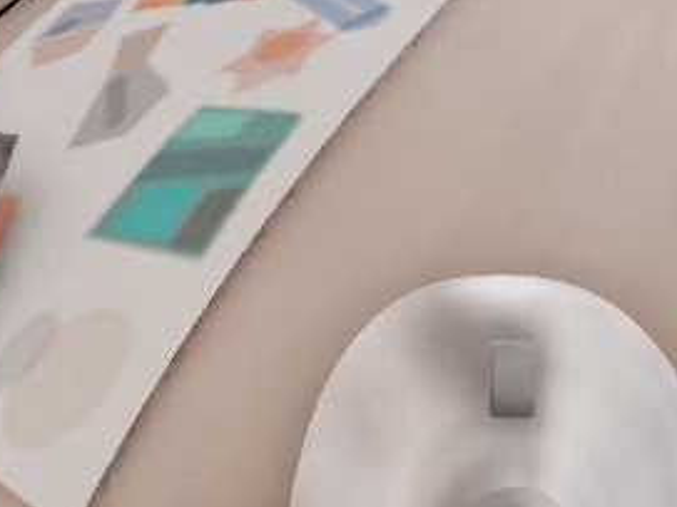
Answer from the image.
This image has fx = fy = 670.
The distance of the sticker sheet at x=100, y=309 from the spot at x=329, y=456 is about 8.5cm.
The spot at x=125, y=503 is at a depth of 12.3cm.
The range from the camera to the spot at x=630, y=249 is 13.5cm.
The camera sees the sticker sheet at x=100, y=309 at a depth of 14.9cm.
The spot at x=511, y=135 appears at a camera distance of 16.0cm.
